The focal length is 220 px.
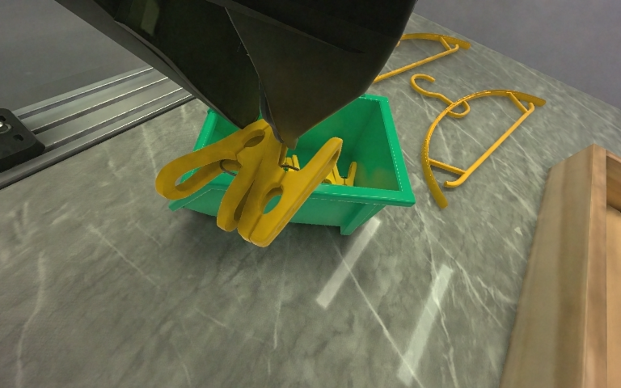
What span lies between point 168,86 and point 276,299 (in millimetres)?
302

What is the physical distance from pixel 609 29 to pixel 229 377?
0.835m

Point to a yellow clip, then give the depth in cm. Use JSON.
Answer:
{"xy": [242, 156], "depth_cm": 8.5}

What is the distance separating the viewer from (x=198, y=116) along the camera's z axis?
0.887 feet

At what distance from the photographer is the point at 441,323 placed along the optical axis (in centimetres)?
19.2

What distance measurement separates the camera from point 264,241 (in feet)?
0.240

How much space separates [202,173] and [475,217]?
0.974 ft

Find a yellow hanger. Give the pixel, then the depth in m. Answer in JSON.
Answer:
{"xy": [444, 39], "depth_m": 0.501}

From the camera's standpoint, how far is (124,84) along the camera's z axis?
0.280 metres

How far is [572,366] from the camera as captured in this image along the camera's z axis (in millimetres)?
144

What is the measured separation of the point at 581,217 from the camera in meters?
0.218

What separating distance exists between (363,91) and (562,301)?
268 mm

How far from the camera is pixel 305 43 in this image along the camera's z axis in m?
0.025

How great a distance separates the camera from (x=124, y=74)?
289 millimetres

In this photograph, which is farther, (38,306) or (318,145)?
(318,145)

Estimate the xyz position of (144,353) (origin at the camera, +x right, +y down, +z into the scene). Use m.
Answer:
(-0.116, 0.111, 0.151)

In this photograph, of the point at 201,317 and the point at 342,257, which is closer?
the point at 201,317

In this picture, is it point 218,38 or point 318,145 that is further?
point 318,145

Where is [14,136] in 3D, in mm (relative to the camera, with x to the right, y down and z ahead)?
(-284, -55, 207)
